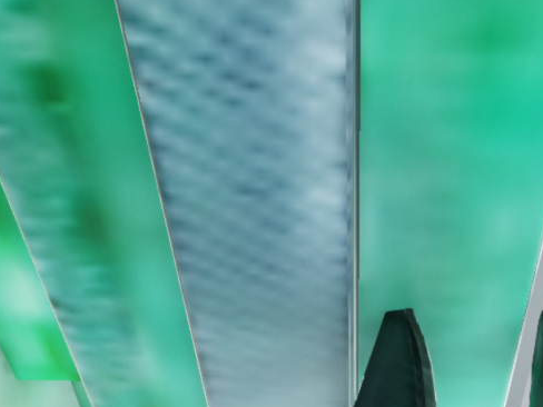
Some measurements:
The surface at [207, 181] appears at a camera distance of 4 inches.
The estimated depth of the surface at [253, 1] from the camera is 3 inches.
The distance from the camera to the surface at [338, 157] is 4 inches.
In camera coordinates, the surface at [526, 118] has a depth of 3 inches.
The z-distance from the camera to the surface at [515, 140] is 3 inches.
In this image, the depth of the surface at [256, 21] is roughly 3 inches.
